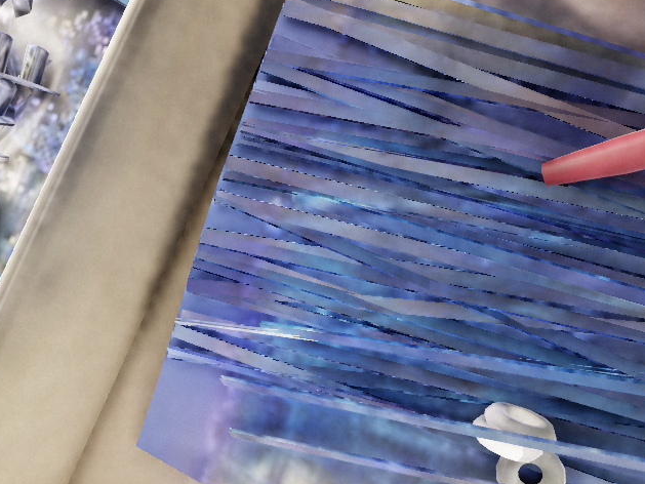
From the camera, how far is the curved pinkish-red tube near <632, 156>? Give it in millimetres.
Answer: 109 millimetres
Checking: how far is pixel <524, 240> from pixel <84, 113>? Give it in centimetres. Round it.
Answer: 11 centimetres
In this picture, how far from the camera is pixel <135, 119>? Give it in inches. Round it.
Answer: 4 inches
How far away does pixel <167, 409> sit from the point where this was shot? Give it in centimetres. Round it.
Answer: 15 centimetres
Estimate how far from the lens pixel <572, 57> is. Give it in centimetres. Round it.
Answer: 12 centimetres
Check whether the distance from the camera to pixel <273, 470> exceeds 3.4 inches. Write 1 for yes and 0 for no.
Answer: 1
